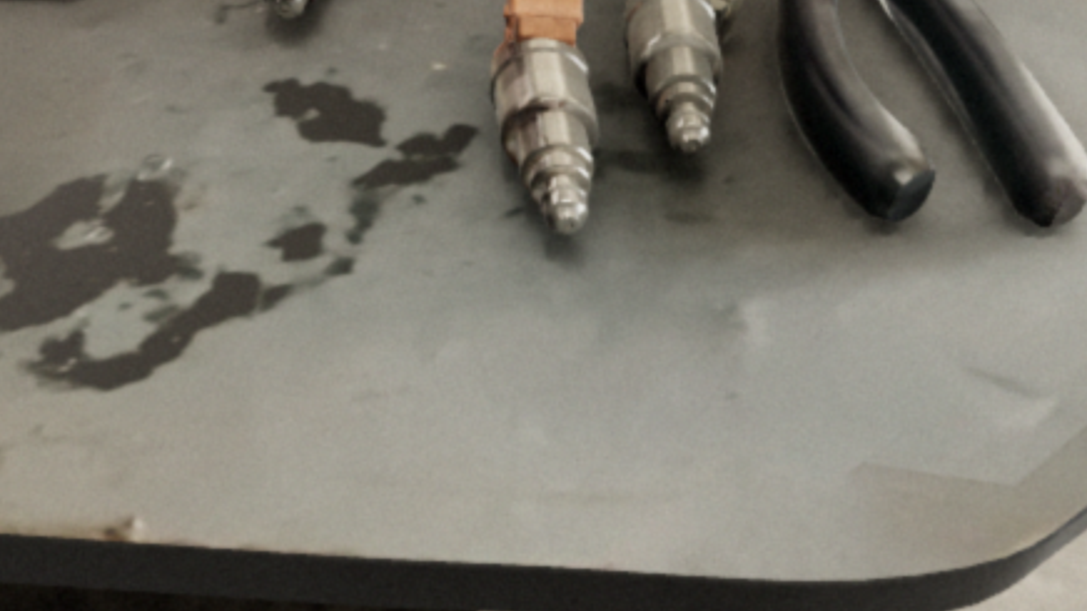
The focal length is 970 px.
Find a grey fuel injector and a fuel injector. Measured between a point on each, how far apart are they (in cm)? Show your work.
Grey fuel injector: at (656, 11), depth ≈ 24.3 cm
Fuel injector: at (522, 71), depth ≈ 22.3 cm
Difference in the image plane ≈ 3.7 cm
Depth difference = 24.3 - 22.3 = 2.0 cm
Distance = sqrt(difference in the image plane^2 + depth difference^2) = sqrt(3.7^2 + 2.0^2) = 4.2 cm
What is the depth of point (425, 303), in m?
0.203
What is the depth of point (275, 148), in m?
0.233
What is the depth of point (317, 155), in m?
0.232
